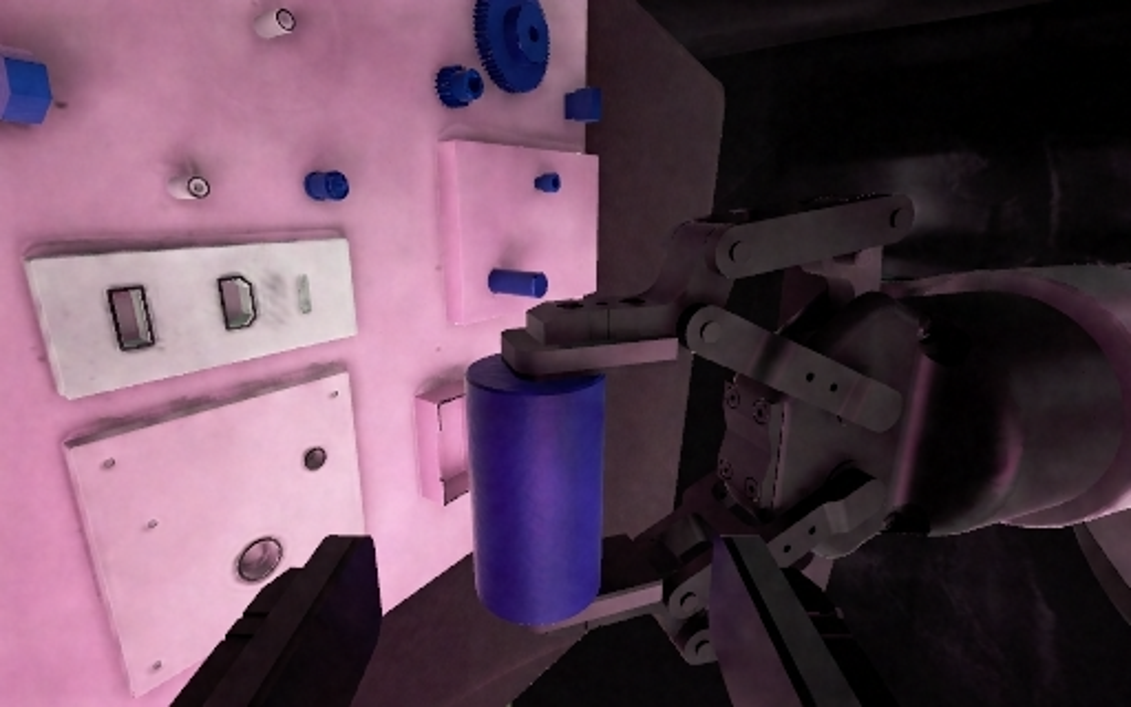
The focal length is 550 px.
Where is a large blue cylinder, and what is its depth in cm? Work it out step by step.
Location: (529, 489)
Edge pixels: (471, 489), (603, 489)
Span in pixels = 603 − 471 = 132 px
Real span ≈ 3.0 cm
Distance = focal length × real span ÷ span in pixels = 550 × 3.0 ÷ 132 = 12.5 cm
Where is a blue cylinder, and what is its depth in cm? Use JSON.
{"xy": [535, 286], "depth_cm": 31.9}
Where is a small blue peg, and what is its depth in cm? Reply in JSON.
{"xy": [336, 182], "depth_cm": 24.3}
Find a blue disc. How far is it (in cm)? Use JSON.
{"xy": [506, 58], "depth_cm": 32.5}
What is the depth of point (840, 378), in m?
0.14
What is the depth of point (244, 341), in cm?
22.9
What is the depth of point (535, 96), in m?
0.37
